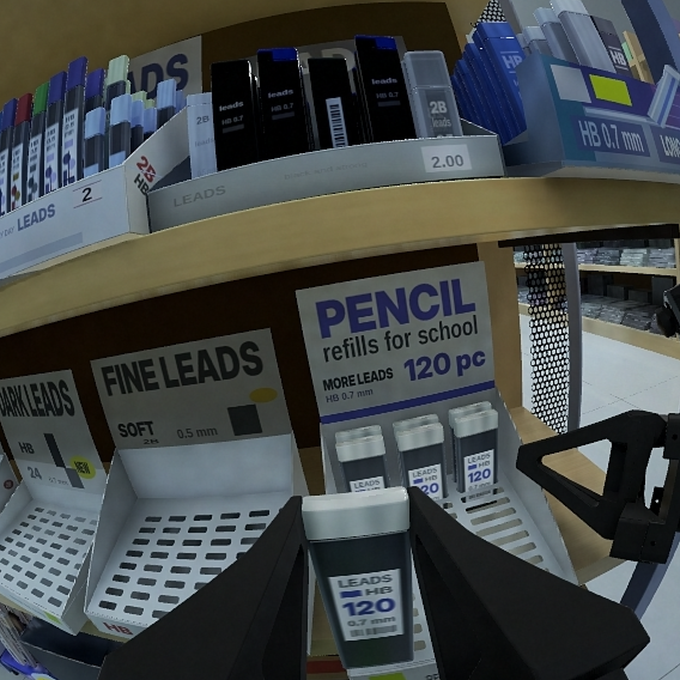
Question: Estimate how far from the lens the blue display box at (572, 116) is. [centimeters]
Answer: 10

Question: Estimate how far from the lens the marker pen at (71, 98) is. [centimeters]
Answer: 13

Question: Estimate how far from the lens the grey lead tube at (383, 608) is. [centimeters]
Answer: 11

Question: Estimate how far from the lens the black tube at (285, 77) is. [centimeters]
Answer: 14

Question: Estimate how far from the lens the empty white display box at (65, 474) is. [centimeters]
Answer: 28

